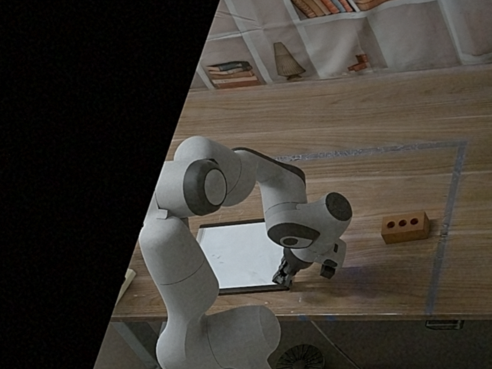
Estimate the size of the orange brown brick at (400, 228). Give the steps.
Real size ≈ 11.0 cm
Edges: (380, 231), (429, 224)
Apparent size = √((429 - 380)² + (231 - 224)²) = 49 px
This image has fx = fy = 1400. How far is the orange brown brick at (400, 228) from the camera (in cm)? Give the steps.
Distance from the camera = focal length · real size / apparent size = 1400 · 11.0 / 49 = 314.3 cm
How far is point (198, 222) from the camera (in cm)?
351.0
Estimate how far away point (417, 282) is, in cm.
311.6
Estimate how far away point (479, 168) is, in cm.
324.0
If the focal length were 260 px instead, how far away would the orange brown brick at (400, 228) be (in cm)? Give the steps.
Distance from the camera = focal length · real size / apparent size = 260 · 11.0 / 49 = 58.4 cm
